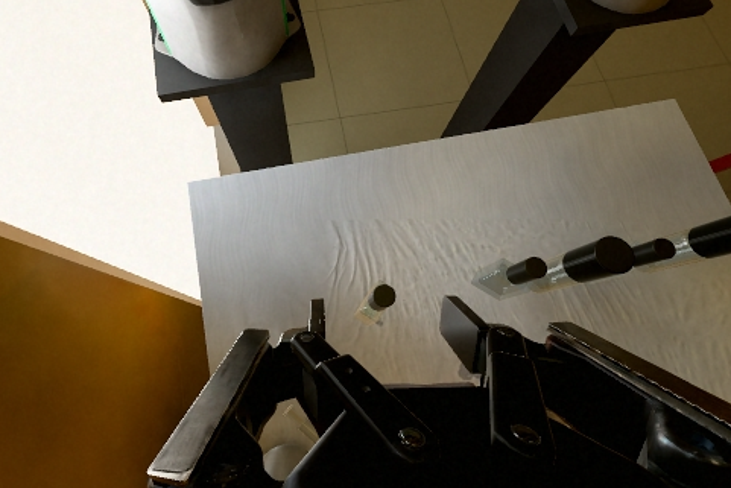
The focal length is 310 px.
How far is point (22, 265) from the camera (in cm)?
21.0
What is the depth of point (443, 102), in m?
1.369
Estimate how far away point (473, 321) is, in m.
0.132
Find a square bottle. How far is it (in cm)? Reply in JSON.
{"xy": [496, 277], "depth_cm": 29.6}
